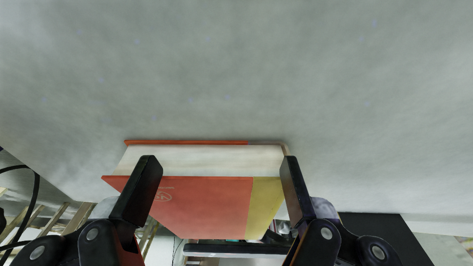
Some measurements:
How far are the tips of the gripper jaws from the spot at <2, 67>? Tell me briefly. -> Looks like 15.5 centimeters.
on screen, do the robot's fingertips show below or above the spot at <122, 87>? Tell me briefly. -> The robot's fingertips appear below the spot at <122, 87> in the shot.
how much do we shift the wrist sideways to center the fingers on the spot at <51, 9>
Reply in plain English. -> 8.5 centimeters to the left to line up with the spot at <51, 9>.
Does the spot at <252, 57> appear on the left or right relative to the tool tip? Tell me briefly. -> Easy: right.
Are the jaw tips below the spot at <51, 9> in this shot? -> Yes.
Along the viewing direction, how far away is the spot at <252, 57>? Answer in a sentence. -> I'd estimate 9.5 centimeters.
